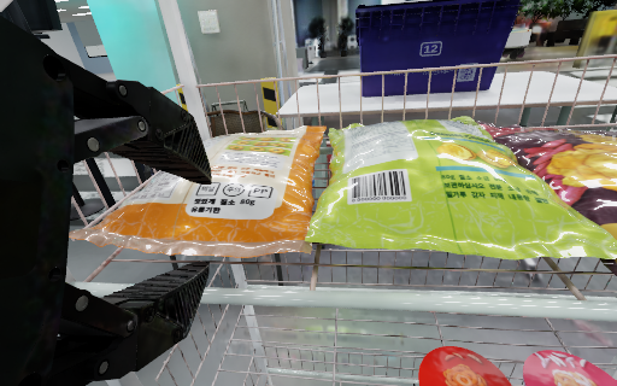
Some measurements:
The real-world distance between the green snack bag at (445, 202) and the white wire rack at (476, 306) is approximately 61 mm.
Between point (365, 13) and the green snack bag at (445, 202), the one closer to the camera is the green snack bag at (445, 202).
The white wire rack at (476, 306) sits 164 mm from the camera.
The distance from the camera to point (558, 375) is 306 mm.
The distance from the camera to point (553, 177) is 211 mm.
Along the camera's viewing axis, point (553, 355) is 325 mm out.
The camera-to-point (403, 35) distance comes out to 1050 mm.
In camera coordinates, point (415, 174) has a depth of 196 mm.
